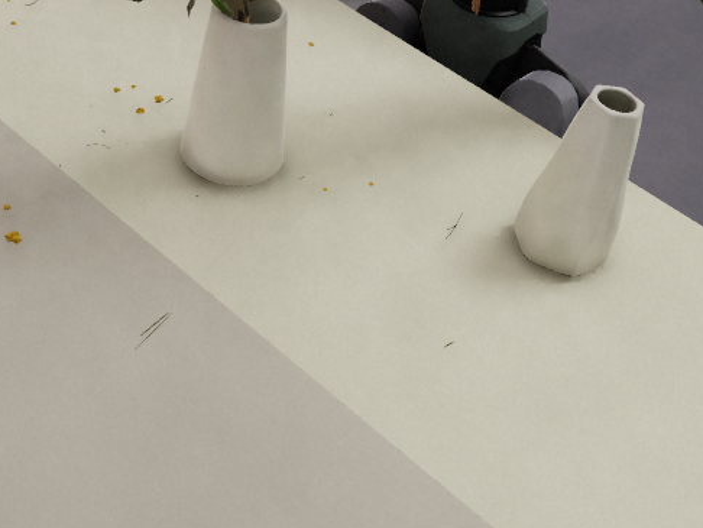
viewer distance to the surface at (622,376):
74.8 centimeters
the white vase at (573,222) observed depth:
78.6 centimeters
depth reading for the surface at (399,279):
78.2 centimeters
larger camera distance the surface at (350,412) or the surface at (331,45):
the surface at (331,45)
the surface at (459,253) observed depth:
81.5 centimeters
